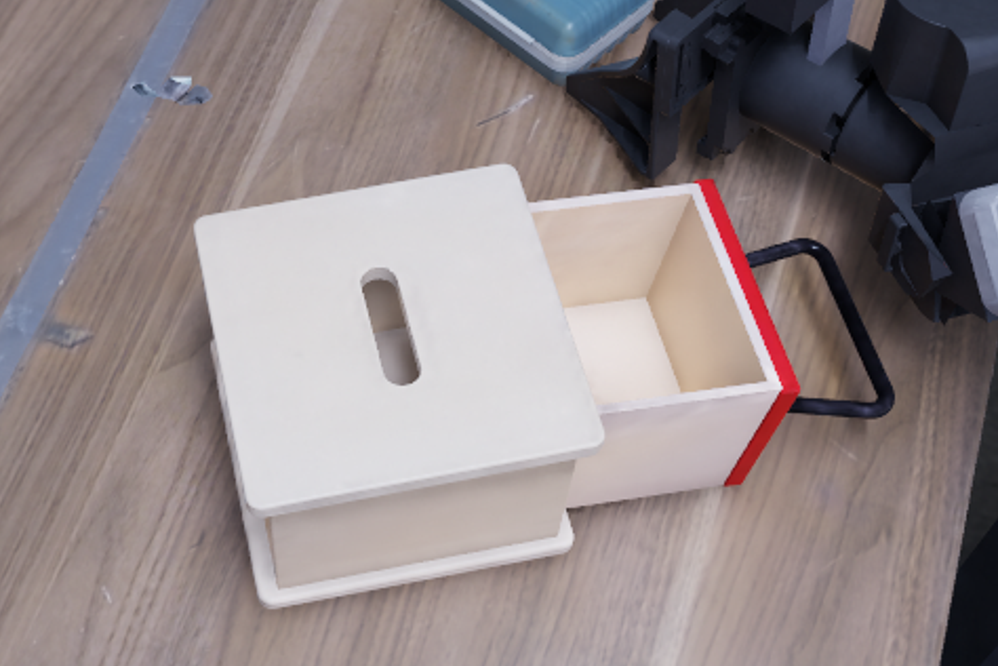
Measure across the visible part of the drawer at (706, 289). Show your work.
Physical size ≈ 14.3 cm
Opposite edges: (692, 181), (734, 484)
Size in the image = sqrt((734 - 692)^2 + (484 - 181)^2) = 306 px
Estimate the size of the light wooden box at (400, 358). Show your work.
Physical size ≈ 18.1 cm
Opposite edges: (368, 188), (442, 575)
Size in the image = sqrt((442 - 368)^2 + (575 - 188)^2) = 394 px
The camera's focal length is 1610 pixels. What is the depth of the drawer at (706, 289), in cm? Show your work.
Distance from the camera = focal length * physical size / size in the image = 1610 * 14.3 / 306 = 75.2 cm
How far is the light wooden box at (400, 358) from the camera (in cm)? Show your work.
Distance from the camera = focal length * physical size / size in the image = 1610 * 18.1 / 394 = 74.0 cm
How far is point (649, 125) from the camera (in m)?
0.839
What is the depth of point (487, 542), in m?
0.737
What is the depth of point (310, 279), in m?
0.706
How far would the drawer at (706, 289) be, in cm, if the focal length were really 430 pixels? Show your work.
Distance from the camera = focal length * physical size / size in the image = 430 * 14.3 / 306 = 20.1 cm
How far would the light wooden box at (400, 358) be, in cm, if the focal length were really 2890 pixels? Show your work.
Distance from the camera = focal length * physical size / size in the image = 2890 * 18.1 / 394 = 132.8 cm
